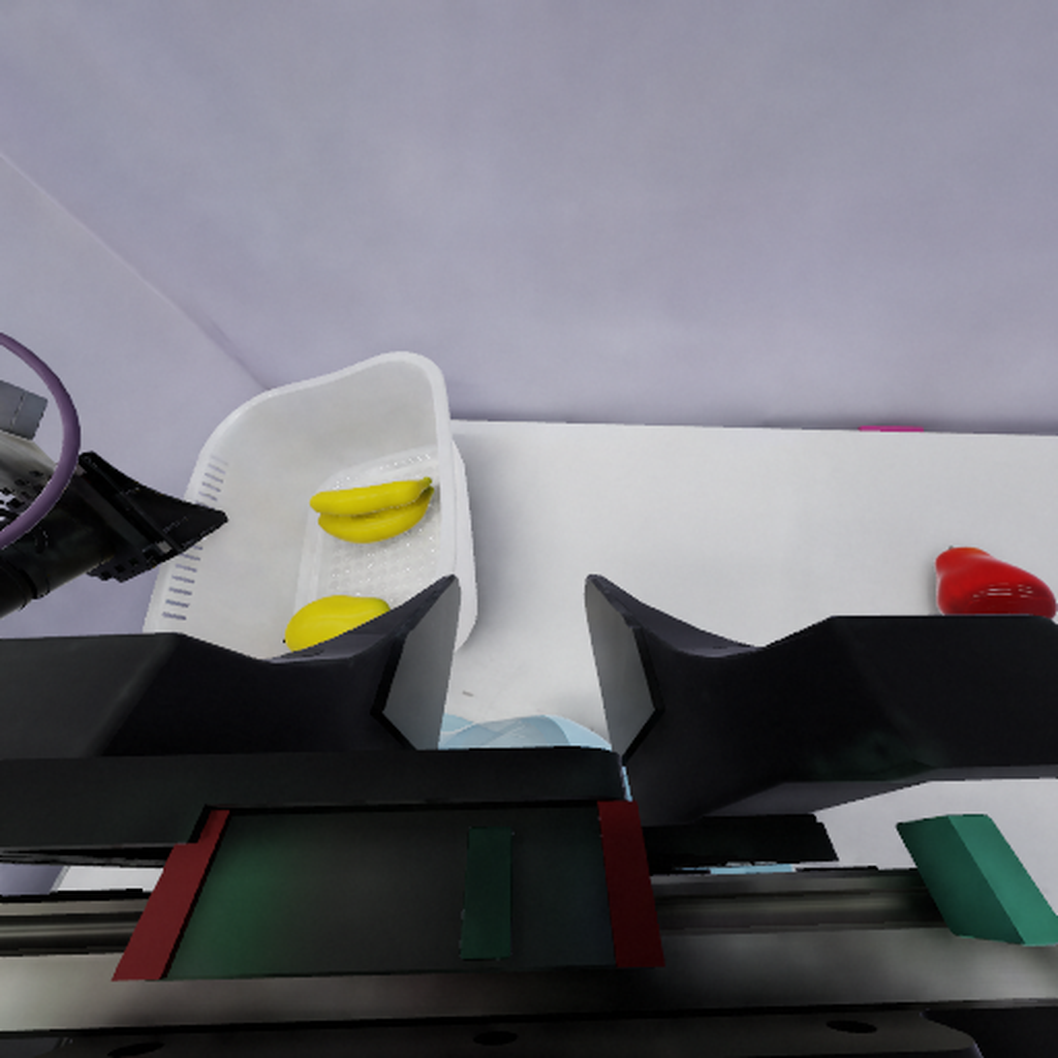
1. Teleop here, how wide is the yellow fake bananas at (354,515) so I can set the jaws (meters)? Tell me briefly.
About 0.068 m, judging by the image.
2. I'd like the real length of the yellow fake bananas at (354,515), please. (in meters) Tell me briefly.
around 0.149 m
